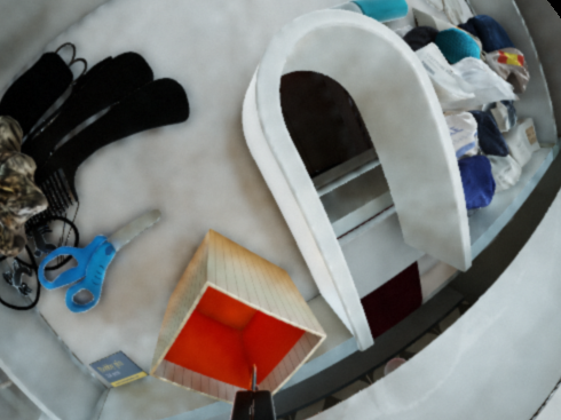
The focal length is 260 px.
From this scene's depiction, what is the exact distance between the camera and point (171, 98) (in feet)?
0.523

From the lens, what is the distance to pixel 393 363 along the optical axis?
1.064 ft

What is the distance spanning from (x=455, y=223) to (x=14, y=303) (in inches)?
15.41

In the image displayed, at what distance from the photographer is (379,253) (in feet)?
0.920

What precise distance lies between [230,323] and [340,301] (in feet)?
0.344

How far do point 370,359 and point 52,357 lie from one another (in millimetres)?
674

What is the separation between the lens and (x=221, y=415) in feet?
1.471

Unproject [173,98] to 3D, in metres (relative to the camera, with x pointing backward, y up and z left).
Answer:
(-0.160, 0.080, 0.073)

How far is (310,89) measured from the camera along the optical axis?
0.803m

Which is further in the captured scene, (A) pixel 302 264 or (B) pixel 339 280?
(A) pixel 302 264

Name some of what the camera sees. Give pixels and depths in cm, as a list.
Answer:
- wooden box [220, 329]: 19.0 cm

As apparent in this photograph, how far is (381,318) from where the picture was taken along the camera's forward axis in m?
0.439

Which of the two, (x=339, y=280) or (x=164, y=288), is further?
(x=164, y=288)

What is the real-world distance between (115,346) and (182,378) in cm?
12.7

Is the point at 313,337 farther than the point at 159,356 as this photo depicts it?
Yes

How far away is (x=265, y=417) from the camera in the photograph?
0.201 ft

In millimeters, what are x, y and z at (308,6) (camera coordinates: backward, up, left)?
(-174, 176, -30)

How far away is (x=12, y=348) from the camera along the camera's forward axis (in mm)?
110
